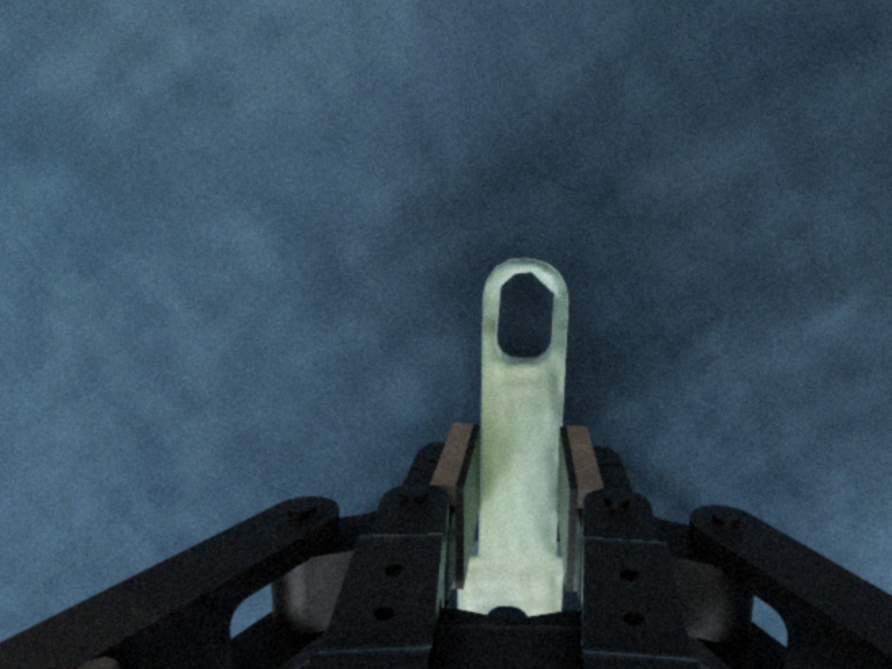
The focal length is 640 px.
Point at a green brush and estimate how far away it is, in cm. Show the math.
Position in the image: (530, 424)
Edge pixels: (509, 606), (529, 258)
Span in pixels = √((529 − 509)² + (606 − 258)²) = 349 px
Real span ≈ 8.9 cm
Distance = focal length × real span / span in pixels = 640 × 8.9 / 349 = 16.3 cm
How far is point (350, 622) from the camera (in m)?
0.074
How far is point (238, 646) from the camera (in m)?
0.105
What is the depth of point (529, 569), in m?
0.163
